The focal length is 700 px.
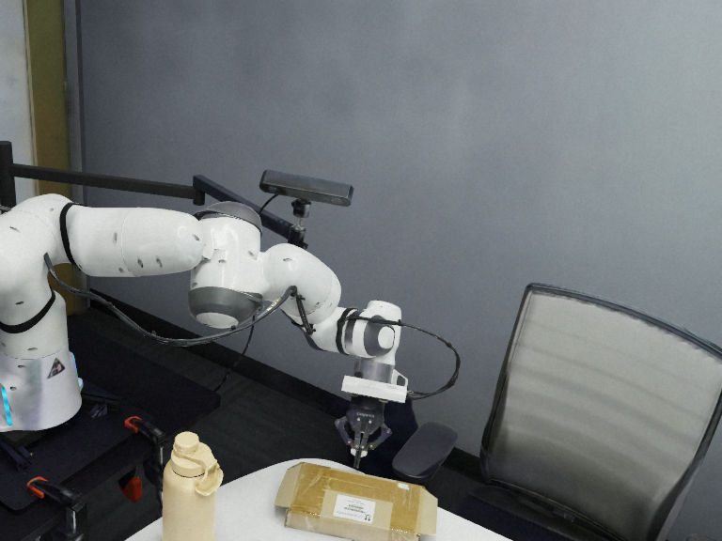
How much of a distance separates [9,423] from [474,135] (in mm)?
1572

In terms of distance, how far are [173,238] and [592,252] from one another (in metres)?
1.495

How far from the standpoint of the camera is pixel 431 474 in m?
1.621

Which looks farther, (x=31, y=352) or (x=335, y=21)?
(x=335, y=21)

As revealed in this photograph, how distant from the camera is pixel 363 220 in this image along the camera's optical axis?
254.0 cm

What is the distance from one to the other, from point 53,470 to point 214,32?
184.9cm

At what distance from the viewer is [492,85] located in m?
2.163

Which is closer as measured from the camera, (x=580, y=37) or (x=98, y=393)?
(x=98, y=393)

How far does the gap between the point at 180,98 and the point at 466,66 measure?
1.199 meters

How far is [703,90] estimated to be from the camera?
1892mm

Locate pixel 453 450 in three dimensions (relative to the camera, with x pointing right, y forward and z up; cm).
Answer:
(35.2, 266.3, -68.4)

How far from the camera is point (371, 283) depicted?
102.70 inches

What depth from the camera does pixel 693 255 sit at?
2.037m

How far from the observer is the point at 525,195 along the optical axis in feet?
7.286

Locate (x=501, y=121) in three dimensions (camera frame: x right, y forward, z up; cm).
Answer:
(43.8, 218.4, 46.4)

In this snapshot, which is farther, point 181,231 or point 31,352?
point 31,352

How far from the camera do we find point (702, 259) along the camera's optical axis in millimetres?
2028
